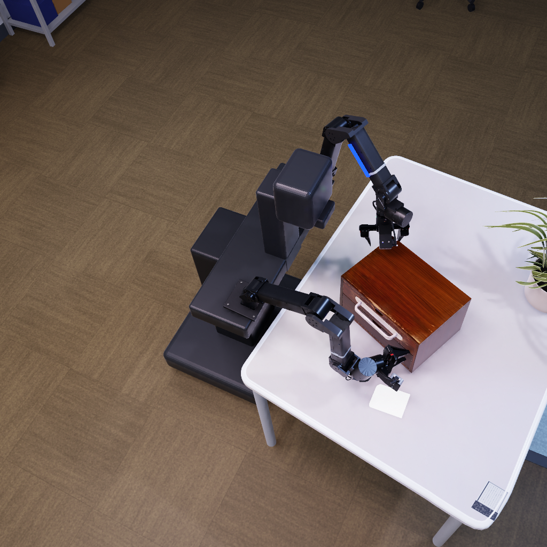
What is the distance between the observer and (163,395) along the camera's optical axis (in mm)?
2868

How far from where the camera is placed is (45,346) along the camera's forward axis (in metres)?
3.064

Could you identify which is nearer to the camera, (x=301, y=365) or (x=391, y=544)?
(x=301, y=365)

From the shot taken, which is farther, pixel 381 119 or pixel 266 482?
pixel 381 119

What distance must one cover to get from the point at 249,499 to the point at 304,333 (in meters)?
0.885

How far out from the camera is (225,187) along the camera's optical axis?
357.4 cm

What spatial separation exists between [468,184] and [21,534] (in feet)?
7.909

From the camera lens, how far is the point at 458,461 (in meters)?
1.873

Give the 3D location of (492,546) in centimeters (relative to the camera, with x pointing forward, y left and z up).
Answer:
(239.8, -88.0, -109.7)

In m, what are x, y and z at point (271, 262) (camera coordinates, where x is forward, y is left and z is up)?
(2.138, 0.009, 0.039)

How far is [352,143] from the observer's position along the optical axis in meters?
1.877

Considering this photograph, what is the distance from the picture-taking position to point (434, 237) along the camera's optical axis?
235.5 cm

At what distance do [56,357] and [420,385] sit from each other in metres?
1.886

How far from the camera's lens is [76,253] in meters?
3.385

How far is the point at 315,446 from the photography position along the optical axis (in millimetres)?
2676

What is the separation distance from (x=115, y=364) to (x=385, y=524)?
1.471 meters

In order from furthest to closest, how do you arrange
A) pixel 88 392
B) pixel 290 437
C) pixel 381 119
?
pixel 381 119
pixel 88 392
pixel 290 437
